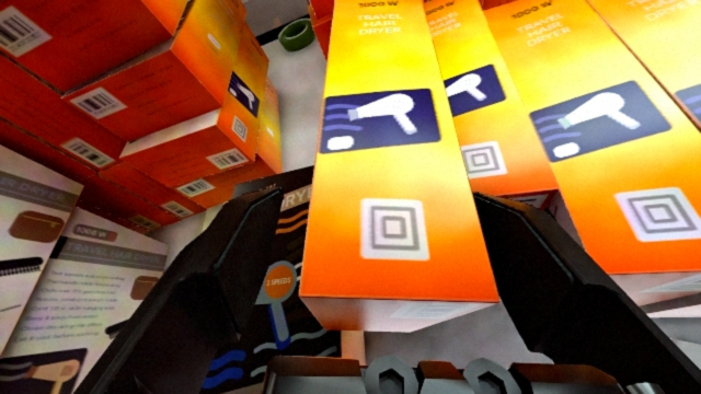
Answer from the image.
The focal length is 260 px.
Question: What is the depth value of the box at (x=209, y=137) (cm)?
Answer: 23.4 centimeters

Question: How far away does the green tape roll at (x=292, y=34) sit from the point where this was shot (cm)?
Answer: 49.0 centimeters

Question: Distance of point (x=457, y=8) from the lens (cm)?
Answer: 19.4 centimeters

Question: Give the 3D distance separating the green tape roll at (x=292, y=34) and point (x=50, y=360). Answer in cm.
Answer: 53.9 centimeters

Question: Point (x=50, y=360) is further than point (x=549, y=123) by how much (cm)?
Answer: 8.4 centimeters

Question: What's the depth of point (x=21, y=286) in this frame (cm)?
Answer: 19.9 centimeters

